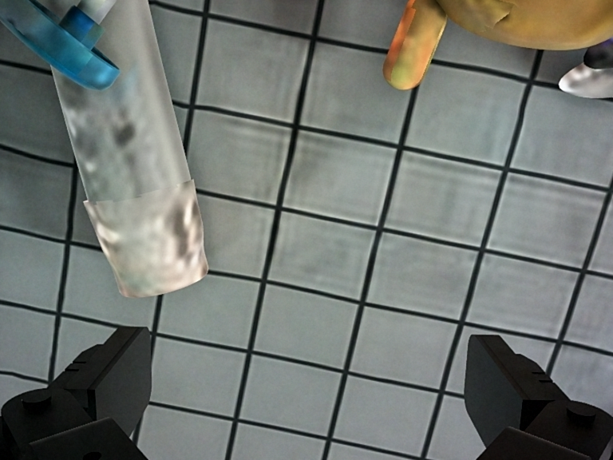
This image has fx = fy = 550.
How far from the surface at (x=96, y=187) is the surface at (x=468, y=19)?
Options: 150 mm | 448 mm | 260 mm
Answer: 150 mm
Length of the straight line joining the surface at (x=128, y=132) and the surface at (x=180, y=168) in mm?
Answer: 25 mm
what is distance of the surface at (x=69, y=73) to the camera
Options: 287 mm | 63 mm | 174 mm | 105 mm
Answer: 174 mm
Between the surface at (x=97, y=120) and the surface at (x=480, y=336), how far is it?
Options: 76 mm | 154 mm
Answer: 154 mm
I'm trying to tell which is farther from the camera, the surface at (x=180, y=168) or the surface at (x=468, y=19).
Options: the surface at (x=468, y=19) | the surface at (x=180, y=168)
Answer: the surface at (x=180, y=168)
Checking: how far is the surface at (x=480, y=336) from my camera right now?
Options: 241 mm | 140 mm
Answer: 140 mm
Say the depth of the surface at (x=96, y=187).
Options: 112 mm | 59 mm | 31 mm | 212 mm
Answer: 212 mm
